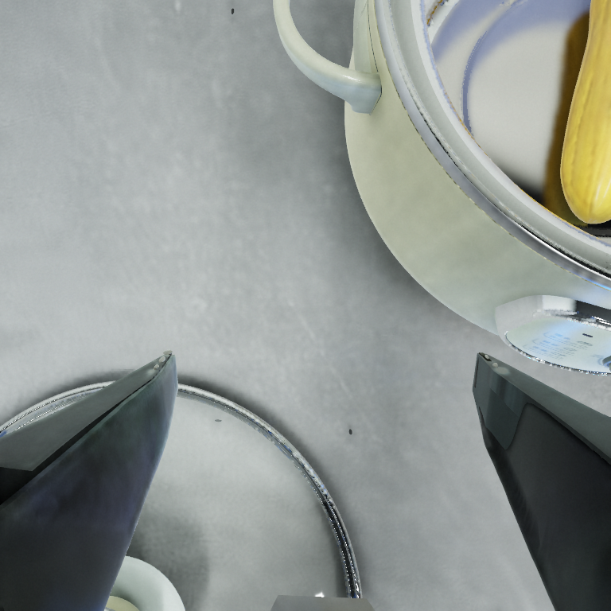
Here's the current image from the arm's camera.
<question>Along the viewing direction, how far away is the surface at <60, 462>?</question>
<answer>8.5 centimeters</answer>
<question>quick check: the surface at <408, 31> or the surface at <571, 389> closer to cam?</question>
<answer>The surface at <408, 31></answer>
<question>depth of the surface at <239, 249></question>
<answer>31.4 centimeters</answer>
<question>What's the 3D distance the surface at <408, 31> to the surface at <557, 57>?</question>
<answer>12.2 centimeters</answer>
